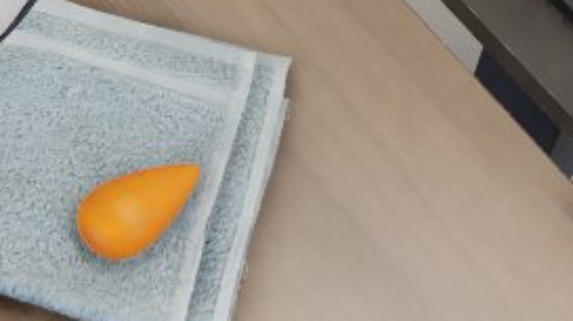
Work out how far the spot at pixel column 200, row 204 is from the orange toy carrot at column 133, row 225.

About 0.05 m

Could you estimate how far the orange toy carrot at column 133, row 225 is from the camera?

About 1.21 m

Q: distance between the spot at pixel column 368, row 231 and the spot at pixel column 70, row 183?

About 0.16 m

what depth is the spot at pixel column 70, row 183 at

About 1.24 m

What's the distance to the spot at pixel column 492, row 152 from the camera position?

About 1.28 m

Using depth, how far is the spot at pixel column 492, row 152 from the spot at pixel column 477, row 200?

About 0.03 m

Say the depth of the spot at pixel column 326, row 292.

About 1.24 m

